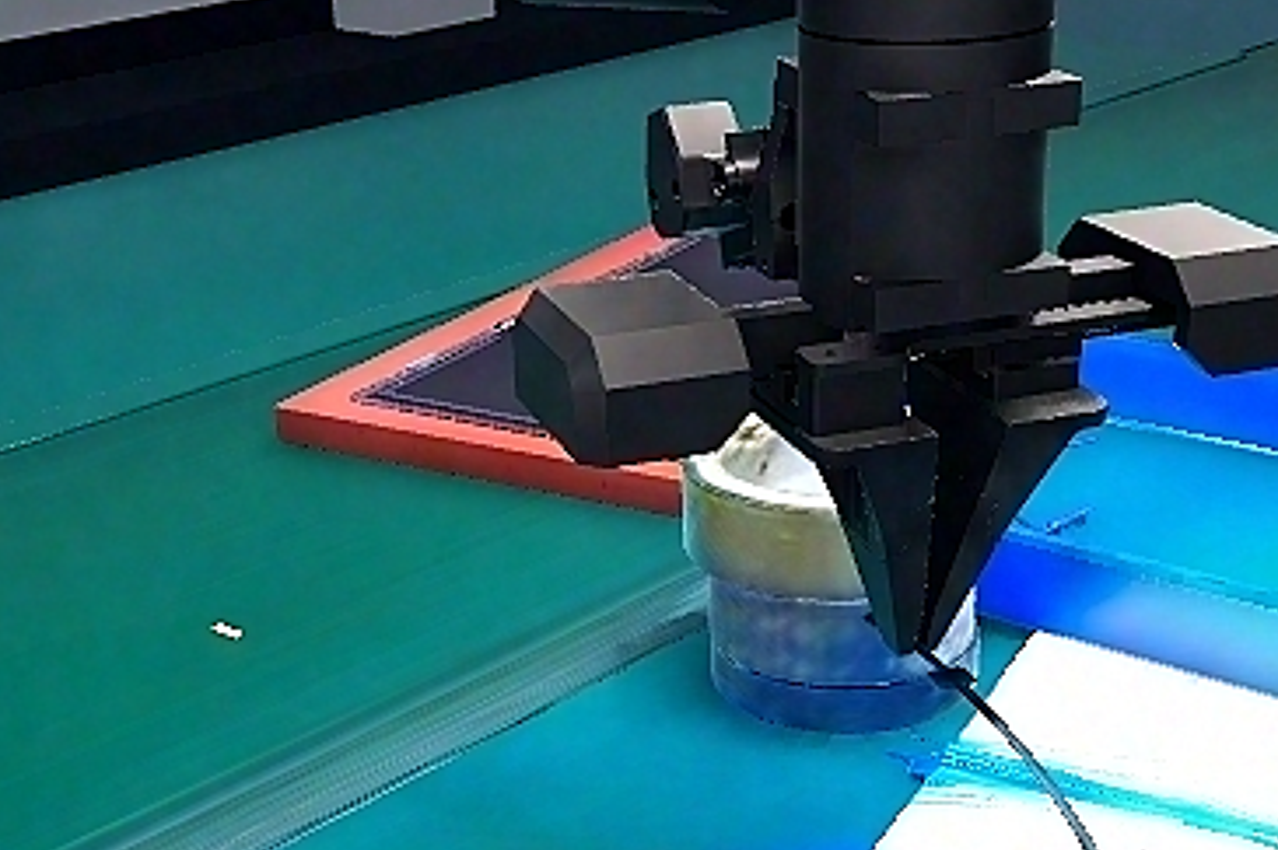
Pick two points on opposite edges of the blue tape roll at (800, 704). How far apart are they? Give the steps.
Real size ≈ 8.4 cm
Edge pixels: (714, 678), (941, 715)
Size in the image = √((941 - 714)² + (715 - 678)²) = 230 px
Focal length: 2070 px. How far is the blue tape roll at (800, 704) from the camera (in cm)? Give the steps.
Depth = focal length · real size / size in the image = 2070 · 8.4 / 230 = 75.6 cm
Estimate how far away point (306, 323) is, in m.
1.228
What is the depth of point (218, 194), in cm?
153.4
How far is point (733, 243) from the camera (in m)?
0.537
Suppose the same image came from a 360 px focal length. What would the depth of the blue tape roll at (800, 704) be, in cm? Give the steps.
Depth = focal length · real size / size in the image = 360 · 8.4 / 230 = 13.1 cm
